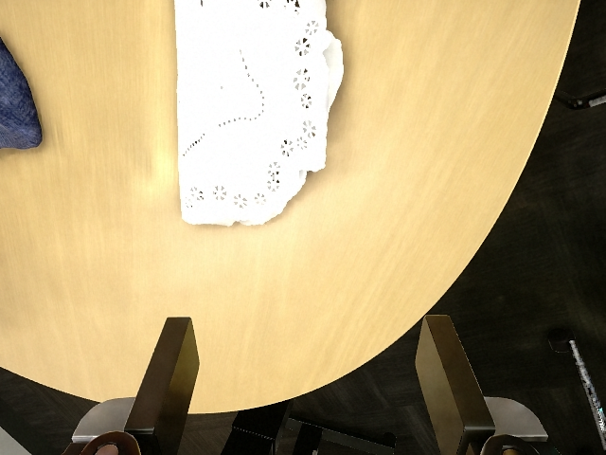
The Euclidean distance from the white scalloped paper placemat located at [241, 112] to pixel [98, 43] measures 0.12 meters.
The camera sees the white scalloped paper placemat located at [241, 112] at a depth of 0.29 meters.
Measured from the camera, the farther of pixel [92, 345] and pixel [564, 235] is pixel [564, 235].
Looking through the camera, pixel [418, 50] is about 0.25 meters away.
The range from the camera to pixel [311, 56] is 0.25 meters.
